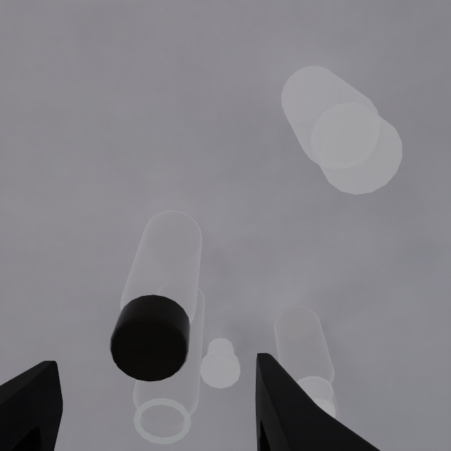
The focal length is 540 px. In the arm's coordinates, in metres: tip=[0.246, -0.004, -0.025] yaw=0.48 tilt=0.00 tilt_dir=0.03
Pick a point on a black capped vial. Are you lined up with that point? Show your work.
Black capped vial: pixel (166, 258)
Where the gripper would land: (161, 355)
Gap right in the image ~ -0.002 m
Gap up in the image ~ 0.012 m
Image right, in the arm's axes = (cos(yaw), sin(yaw)) = (cos(0.48), sin(0.48)) = (0.887, 0.462)
Image up, in the arm's axes = (-sin(yaw), cos(yaw)) = (-0.462, 0.887)
Move = gap right * image right + gap up * image up = -0.002 * (0.887, 0.462) + 0.012 * (-0.462, 0.887) = (-0.007, 0.010) m
Goal = tip + move = (0.246, -0.004) + (-0.007, 0.010) = (0.239, 0.006) m
Length of the move = sqrt((-0.007)**2 + 0.010**2) = 0.012 m
Lined up (within 0.02 m)? 0.012 < 0.02, so yes
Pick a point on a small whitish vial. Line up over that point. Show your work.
Small whitish vial: pixel (347, 127)
Where the gripper would land: (161, 355)
Gap right in the image ~ 0.040 m
Gap up in the image ~ 0.057 m
Image right, in the arm's axes = (cos(yaw), sin(yaw)) = (cos(0.48), sin(0.48)) = (0.887, 0.462)
Image up, in the arm's axes = (-sin(yaw), cos(yaw)) = (-0.462, 0.887)
Move = gap right * image right + gap up * image up = 0.040 * (0.887, 0.462) + 0.057 * (-0.462, 0.887) = (0.009, 0.069) m
Goal = tip + move = (0.246, -0.004) + (0.009, 0.069) = (0.255, 0.065) m
Length of the move = sqrt(0.009**2 + 0.069**2) = 0.070 m
Lined up before the move (within 0.02 m)? 0.070 >= 0.02, so no
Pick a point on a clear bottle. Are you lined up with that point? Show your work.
Clear bottle: pixel (301, 344)
Where the gripper would land: (161, 355)
Gap right in the image ~ 0.042 m
Gap up in the image ~ -0.028 m, ignoring height (the point only appears above the landing spot because of the viewpoint)
Image right, in the arm's axes = (cos(yaw), sin(yaw)) = (cos(0.48), sin(0.48)) = (0.887, 0.462)
Image up, in the arm's axes = (-sin(yaw), cos(yaw)) = (-0.462, 0.887)
Move = gap right * image right + gap up * image up = 0.042 * (0.887, 0.462) + (-0.028) * (-0.462, 0.887) = (0.050, -0.005) m
Goal = tip + move = (0.246, -0.004) + (0.050, -0.005) = (0.296, -0.009) m
Length of the move = sqrt(0.050**2 + (-0.005)**2) = 0.050 m
Lined up (within 0.02 m)? 0.050 >= 0.02, so no
